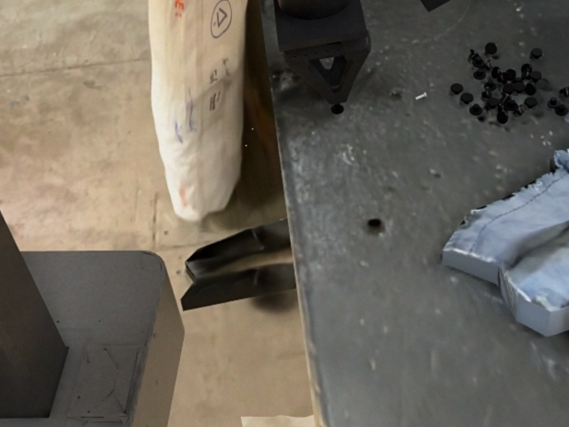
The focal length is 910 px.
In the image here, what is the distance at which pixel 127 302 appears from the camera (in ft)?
5.057

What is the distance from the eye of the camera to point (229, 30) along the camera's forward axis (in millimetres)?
1635

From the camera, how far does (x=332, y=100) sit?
0.749m

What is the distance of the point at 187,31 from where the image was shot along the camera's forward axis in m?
1.629

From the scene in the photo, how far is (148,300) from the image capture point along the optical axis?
1.540 metres

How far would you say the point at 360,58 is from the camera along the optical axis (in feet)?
2.292

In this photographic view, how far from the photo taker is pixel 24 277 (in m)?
1.323

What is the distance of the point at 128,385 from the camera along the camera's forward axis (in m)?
1.440

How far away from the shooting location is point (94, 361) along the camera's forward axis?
147.4 centimetres
